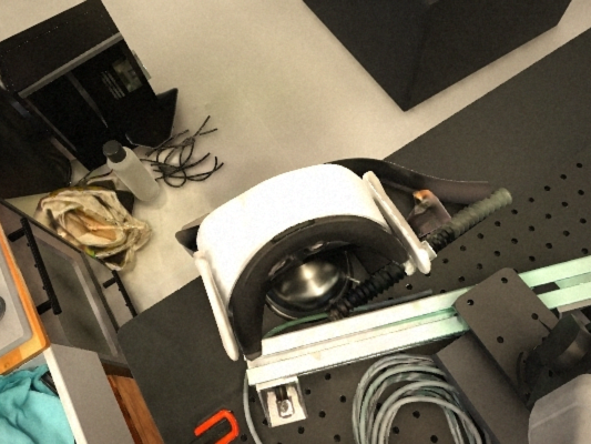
Please tell me the depth of the floor cables at (149, 153) as seen from the camera.
a) 4.6 feet b) 7.2 feet

a

How far is the floor cables at (149, 153) located from pixel (536, 325)?
a) 4.2 feet b) 2.8 feet

a

Distance from pixel (550, 150) to the flask at (141, 183)?
a) 2.1 feet b) 5.8 feet c) 3.5 feet d) 1.3 feet

c

Say the depth of the oven drawer at (119, 303).
a) 5.3 feet b) 3.7 feet c) 2.6 feet d) 1.8 feet

b

Check whether pixel (536, 325) lies at a greater depth than pixel (327, 94).
a) Yes b) No

b

Who is nearer to the camera, pixel (171, 124) or pixel (317, 14)?
a) pixel (317, 14) b) pixel (171, 124)

b

Give me the depth of the flask at (141, 183).
a) 15.6 feet b) 4.2 feet c) 8.1 feet d) 2.2 feet

b

Pixel (550, 150) and the open black box at (97, 72): which one is nearer to the camera?
a) the open black box at (97, 72) b) pixel (550, 150)

b

